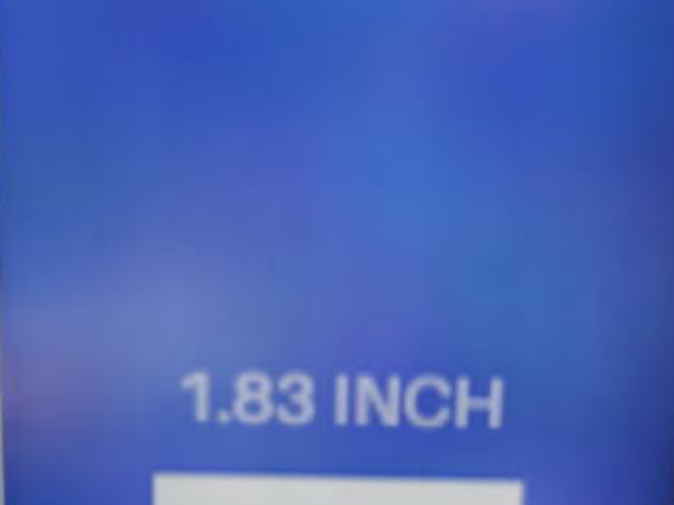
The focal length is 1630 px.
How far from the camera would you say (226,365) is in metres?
0.14

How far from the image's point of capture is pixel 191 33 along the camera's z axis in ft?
0.45

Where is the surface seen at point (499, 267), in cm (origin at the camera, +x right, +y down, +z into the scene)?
(1.4, 0.1, 14.0)

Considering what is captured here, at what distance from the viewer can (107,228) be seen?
0.14m

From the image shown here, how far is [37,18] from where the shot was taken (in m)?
0.14

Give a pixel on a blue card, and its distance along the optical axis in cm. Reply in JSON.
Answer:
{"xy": [345, 57], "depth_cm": 13.6}

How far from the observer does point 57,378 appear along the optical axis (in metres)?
0.14

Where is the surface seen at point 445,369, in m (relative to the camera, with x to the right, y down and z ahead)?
(0.009, 0.010, 0.142)

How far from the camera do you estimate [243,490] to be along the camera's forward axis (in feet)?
0.47

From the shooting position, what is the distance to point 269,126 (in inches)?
5.41

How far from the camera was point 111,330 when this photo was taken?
141mm
